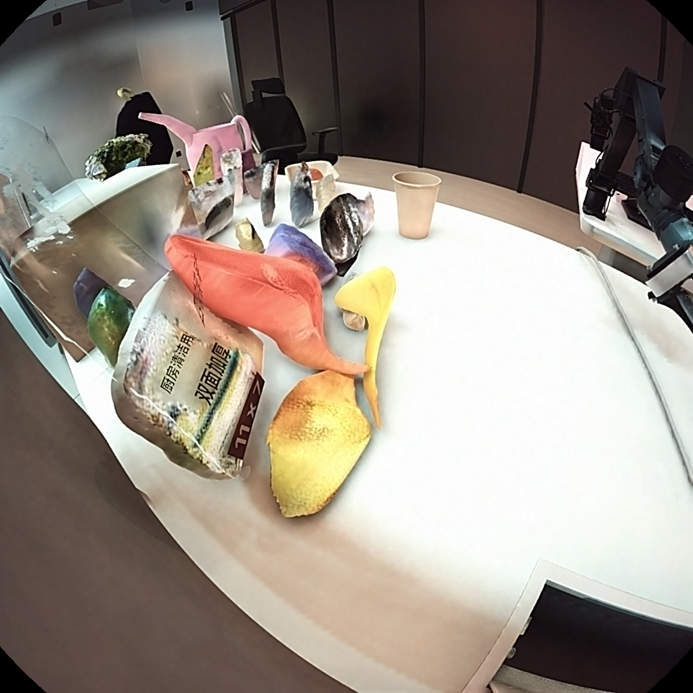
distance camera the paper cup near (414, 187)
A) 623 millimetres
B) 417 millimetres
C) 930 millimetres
B

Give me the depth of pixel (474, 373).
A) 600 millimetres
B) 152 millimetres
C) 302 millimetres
C

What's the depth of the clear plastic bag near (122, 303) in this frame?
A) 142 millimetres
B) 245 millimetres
A

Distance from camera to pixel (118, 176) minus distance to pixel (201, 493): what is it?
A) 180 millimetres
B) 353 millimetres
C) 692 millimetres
A

